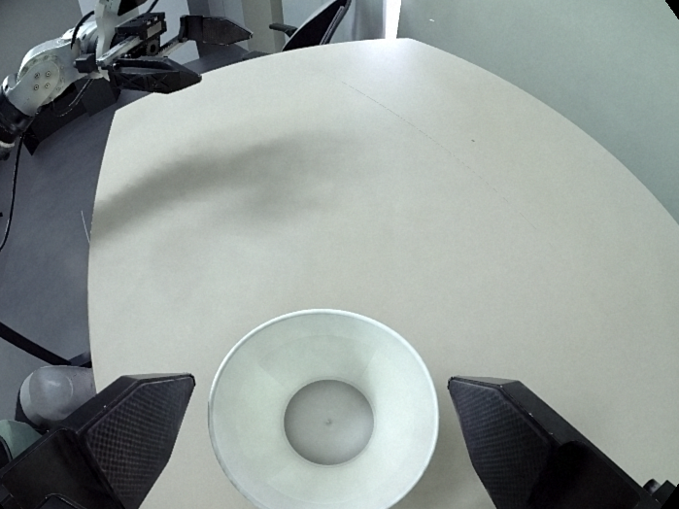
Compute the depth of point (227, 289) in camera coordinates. About 19.4 centimeters
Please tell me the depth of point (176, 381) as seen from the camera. About 7.0 centimeters
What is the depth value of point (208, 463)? About 12.6 centimeters
